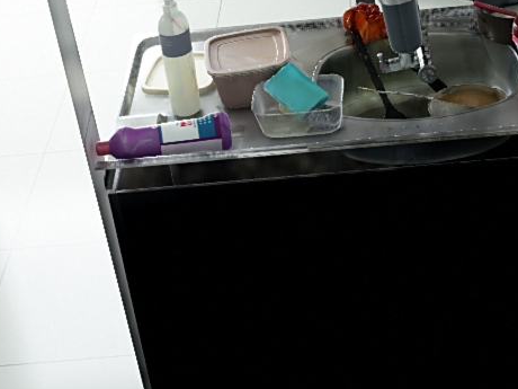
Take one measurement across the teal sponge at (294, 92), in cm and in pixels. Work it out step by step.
Real span ≈ 7.2 cm
Opposite edges: (284, 105), (308, 77)
Span in the image = √((308 - 284)² + (105 - 77)²) = 37 px
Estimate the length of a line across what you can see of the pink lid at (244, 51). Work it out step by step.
Real span ≈ 16.6 cm
Opposite edges: (205, 58), (289, 44)
Span in the image = √((289 - 205)² + (58 - 44)²) = 85 px
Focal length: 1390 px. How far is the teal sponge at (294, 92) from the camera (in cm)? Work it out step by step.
Depth = focal length × real span / span in the image = 1390 × 7.2 / 37 = 270.5 cm
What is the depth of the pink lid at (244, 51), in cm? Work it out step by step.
Depth = focal length × real span / span in the image = 1390 × 16.6 / 85 = 271.5 cm
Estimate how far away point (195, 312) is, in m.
2.69
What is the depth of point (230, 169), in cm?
309.9
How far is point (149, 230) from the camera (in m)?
2.59
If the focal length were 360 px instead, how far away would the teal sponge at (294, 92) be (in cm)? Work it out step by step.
Depth = focal length × real span / span in the image = 360 × 7.2 / 37 = 70.1 cm
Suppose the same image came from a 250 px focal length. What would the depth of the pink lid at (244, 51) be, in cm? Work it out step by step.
Depth = focal length × real span / span in the image = 250 × 16.6 / 85 = 48.8 cm
